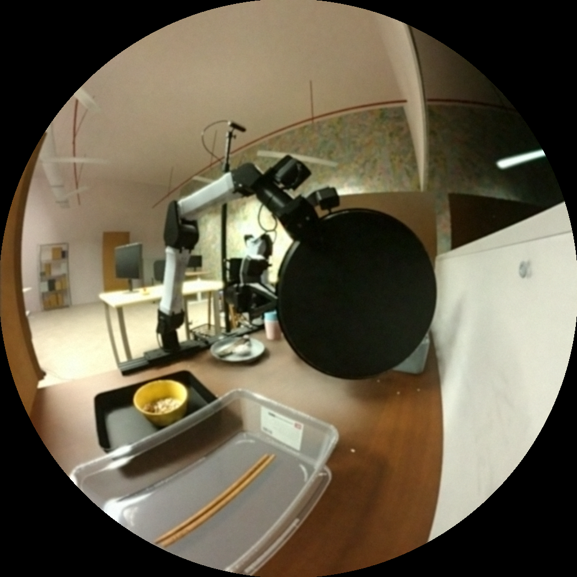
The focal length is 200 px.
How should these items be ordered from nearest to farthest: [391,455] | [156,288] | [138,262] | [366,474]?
[366,474] → [391,455] → [138,262] → [156,288]

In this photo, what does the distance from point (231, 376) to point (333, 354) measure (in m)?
0.308

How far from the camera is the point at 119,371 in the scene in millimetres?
419

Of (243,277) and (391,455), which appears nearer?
(391,455)

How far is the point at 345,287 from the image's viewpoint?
1.186 ft

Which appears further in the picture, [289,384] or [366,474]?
[289,384]

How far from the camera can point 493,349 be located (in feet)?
0.533

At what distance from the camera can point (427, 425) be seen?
275 mm

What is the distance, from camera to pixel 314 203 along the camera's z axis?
392 mm

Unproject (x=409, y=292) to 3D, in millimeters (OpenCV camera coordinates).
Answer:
(245, 7, 352)

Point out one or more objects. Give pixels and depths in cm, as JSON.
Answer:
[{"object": "yellow bowl", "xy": [169, 391], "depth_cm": 36.2}, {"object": "black round tray", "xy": [370, 327], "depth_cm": 36.1}]

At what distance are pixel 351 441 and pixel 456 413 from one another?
0.207 meters

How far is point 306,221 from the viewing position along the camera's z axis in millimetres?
349

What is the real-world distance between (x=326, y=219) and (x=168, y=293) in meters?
0.466

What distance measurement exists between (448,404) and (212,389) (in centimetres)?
56.4

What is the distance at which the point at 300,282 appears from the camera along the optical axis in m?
0.367

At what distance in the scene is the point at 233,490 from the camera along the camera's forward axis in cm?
16.9

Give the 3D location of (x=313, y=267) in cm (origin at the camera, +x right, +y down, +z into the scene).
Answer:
(4.6, -3.8, 36.4)
